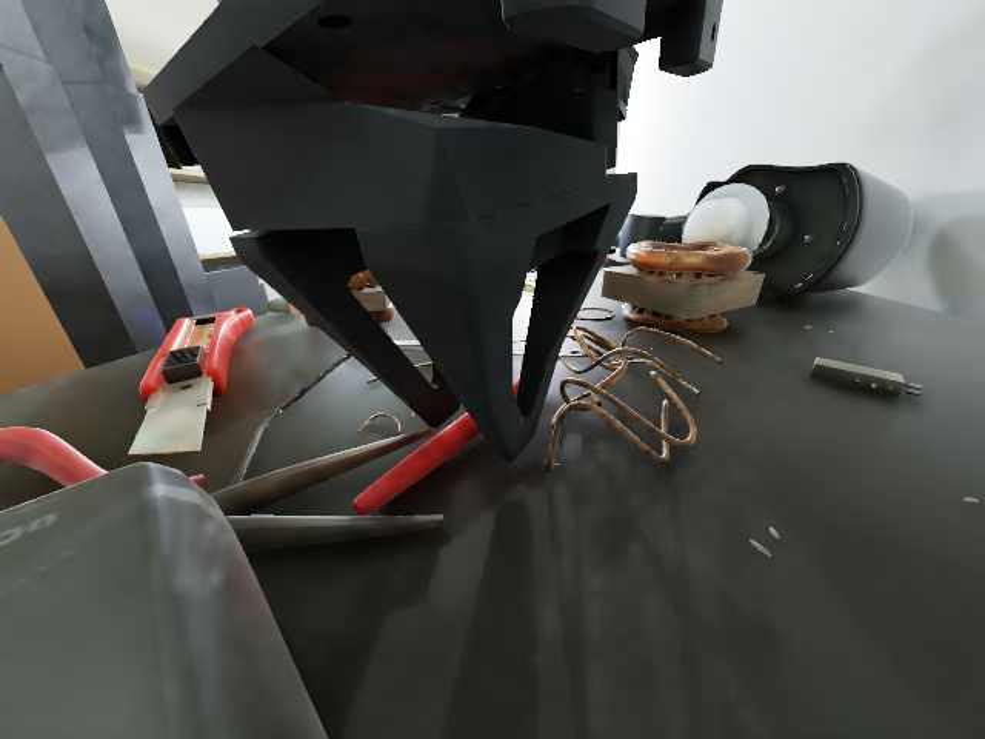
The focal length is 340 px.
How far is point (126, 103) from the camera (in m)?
0.407
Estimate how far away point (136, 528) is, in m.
0.037
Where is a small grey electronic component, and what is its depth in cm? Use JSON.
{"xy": [882, 385], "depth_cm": 14.5}
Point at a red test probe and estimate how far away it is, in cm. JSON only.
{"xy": [385, 487], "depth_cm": 9.2}
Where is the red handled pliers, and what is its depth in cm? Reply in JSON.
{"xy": [360, 527], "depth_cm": 8.2}
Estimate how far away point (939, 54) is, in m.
0.289
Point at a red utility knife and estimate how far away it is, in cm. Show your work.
Location: (186, 388)
Edge pixels: (149, 365), (220, 395)
Apparent size = √((220 - 149)² + (395 - 365)²) = 77 px
Physical size ≈ 3.3 cm
Distance = focal length × physical size / apparent size = 340 × 3.3 / 77 = 14.6 cm
